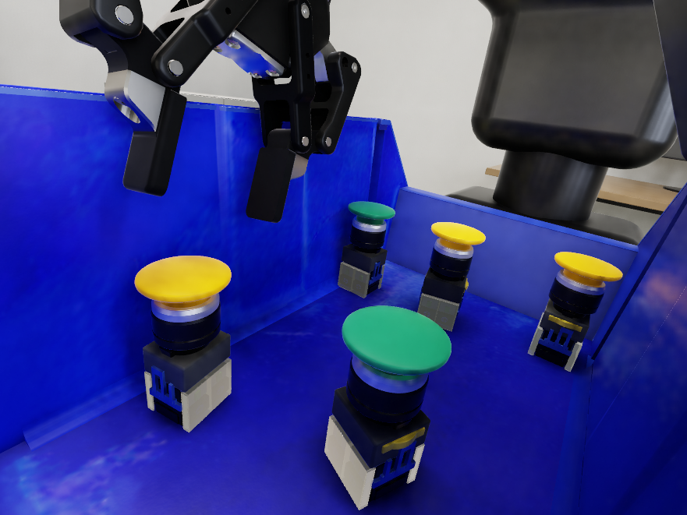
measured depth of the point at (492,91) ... 416 millimeters
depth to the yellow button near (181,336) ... 155 millimeters
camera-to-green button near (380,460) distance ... 141 millimeters
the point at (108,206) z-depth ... 159 millimeters
